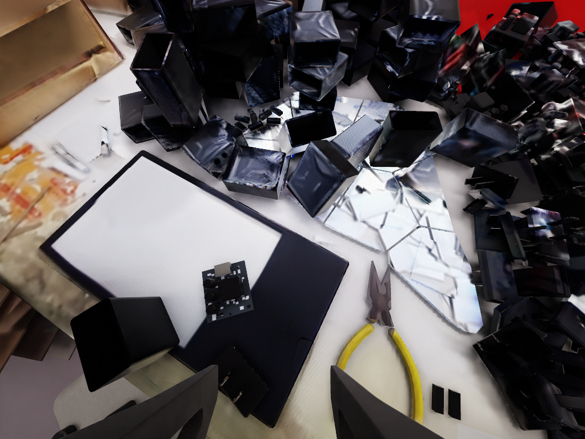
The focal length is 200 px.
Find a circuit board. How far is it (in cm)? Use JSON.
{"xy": [233, 291], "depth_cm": 15.7}
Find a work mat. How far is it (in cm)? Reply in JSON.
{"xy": [134, 219], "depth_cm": 19.2}
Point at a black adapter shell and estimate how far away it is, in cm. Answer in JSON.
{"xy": [144, 324], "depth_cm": 13.2}
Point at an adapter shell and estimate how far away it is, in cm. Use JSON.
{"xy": [428, 76], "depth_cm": 20.4}
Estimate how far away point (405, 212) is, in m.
0.20
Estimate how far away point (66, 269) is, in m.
0.17
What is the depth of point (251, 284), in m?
0.17
